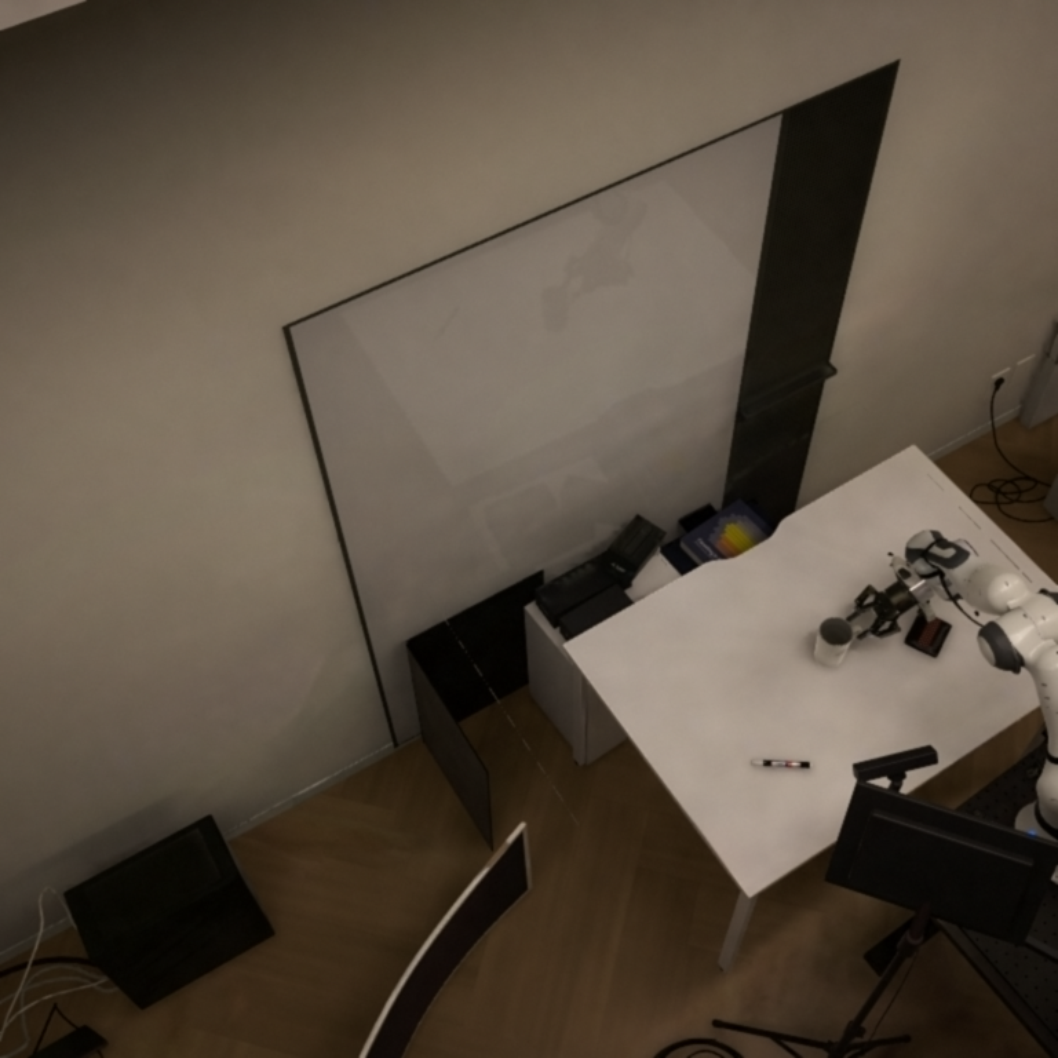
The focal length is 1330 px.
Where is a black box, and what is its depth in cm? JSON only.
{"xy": [218, 915], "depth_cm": 348.5}
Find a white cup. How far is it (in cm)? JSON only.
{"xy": [831, 630], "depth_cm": 339.6}
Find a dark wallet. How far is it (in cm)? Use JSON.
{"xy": [929, 631], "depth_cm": 343.9}
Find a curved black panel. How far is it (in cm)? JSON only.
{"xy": [511, 857], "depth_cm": 352.4}
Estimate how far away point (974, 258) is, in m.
3.780
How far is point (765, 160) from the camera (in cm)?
294.9
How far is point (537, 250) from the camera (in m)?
2.768
